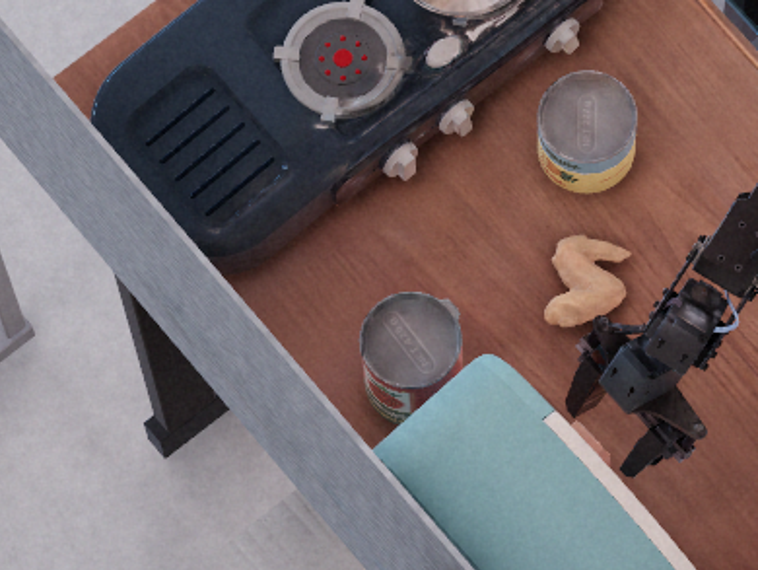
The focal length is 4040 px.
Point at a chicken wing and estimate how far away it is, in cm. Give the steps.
Location: (585, 277)
Endpoints: (562, 279), (625, 288)
Apparent size = sqrt((625 - 562)**2 + (288 - 279)**2) = 64 px
Real size ~ 4.2 cm
Depth = focal length * real size / apparent size = 4040 * 4.2 / 64 = 265.1 cm
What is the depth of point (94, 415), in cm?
336.7
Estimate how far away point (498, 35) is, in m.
2.668
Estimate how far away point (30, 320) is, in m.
3.398
